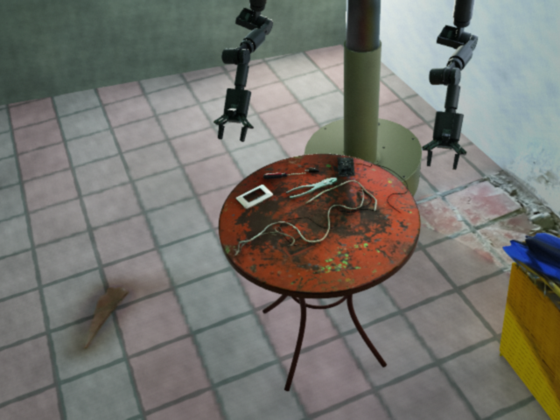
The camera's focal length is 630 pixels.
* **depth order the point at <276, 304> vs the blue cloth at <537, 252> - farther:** The point at <276, 304>
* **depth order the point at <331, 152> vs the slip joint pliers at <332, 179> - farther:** The point at <331, 152>
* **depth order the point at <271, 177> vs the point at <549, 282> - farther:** The point at <271, 177>
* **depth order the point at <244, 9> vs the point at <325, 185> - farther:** The point at <244, 9>
